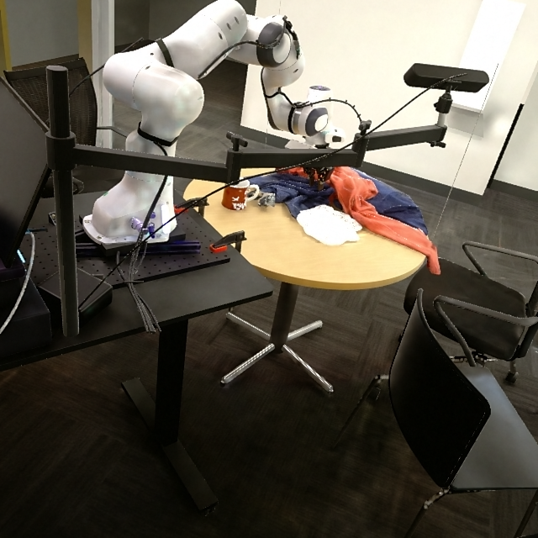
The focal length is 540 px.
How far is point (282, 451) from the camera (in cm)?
193.9
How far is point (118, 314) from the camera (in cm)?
110.5
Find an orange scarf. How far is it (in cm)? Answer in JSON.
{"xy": [356, 190], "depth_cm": 201.8}
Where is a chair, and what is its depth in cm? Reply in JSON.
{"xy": [477, 303], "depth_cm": 208.1}
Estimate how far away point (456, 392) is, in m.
1.271
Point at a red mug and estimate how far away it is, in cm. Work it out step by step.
Position in the image: (239, 194)
Endpoints: (221, 203), (258, 189)
Size in the image = √((258 - 221)² + (203 - 189)²) = 40 px
Physical size ≈ 14.4 cm
Distance from the camera = focal length × physical size / size in the image = 540 × 14.4 / 40 = 194.4 cm
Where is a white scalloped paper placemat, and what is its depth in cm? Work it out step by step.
Position in the image: (322, 214)
Endpoints: (299, 213), (358, 238)
Size in the image = √((358 - 299)² + (238 - 213)²) = 64 px
Physical size ≈ 22.7 cm
Distance from the camera = focal length × physical size / size in the image = 540 × 22.7 / 64 = 191.5 cm
